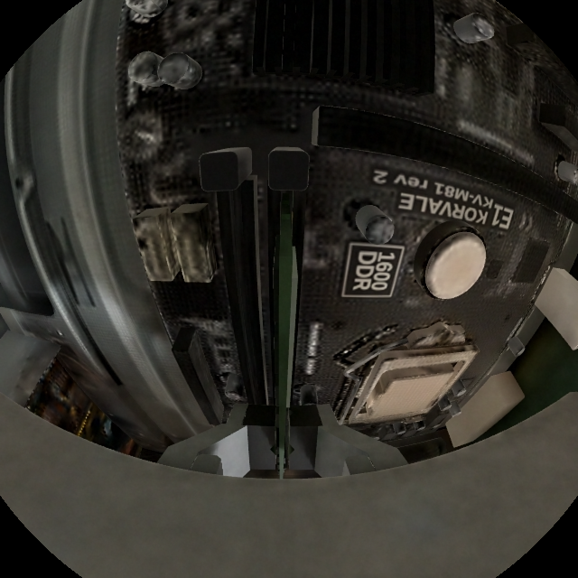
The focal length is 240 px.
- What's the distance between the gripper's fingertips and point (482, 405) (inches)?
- 4.7 in from the fingertips.
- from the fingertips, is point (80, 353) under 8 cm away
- no
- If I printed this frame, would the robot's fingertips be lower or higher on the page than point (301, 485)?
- In the frame, the robot's fingertips appear higher than point (301, 485).
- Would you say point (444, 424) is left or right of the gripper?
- Right, as far as I can tell.
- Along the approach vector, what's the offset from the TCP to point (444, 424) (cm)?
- Still 5.1 cm.
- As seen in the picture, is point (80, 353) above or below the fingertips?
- In the picture, point (80, 353) is above the fingertips.
